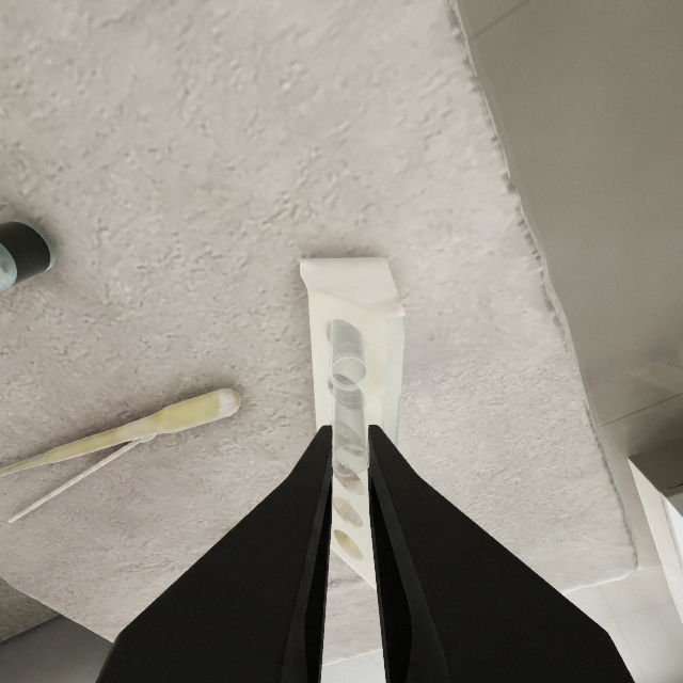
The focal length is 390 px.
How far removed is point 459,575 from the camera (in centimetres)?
5.2

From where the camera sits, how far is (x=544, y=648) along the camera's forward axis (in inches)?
1.61

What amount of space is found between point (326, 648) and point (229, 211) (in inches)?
13.48

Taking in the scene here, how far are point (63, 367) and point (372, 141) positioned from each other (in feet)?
0.59

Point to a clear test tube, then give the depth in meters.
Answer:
(353, 376), 0.116 meters

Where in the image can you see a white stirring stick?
(143,439)

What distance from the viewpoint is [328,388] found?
0.14 meters

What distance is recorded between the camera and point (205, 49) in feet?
0.43

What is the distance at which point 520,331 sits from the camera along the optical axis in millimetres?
181

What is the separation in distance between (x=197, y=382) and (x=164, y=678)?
0.17 meters

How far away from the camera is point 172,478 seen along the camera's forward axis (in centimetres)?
22.7

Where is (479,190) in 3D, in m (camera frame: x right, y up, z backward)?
(0.054, 0.059, -0.152)

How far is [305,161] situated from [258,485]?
0.18 meters

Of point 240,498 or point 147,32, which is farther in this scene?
point 240,498

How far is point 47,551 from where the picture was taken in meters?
0.26

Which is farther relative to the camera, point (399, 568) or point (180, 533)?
point (180, 533)

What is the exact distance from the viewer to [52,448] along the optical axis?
0.22 meters

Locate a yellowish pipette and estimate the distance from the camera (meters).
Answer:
[203, 413], 0.186 meters

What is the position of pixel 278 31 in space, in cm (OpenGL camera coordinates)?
(-2.1, 10.3, -13.0)
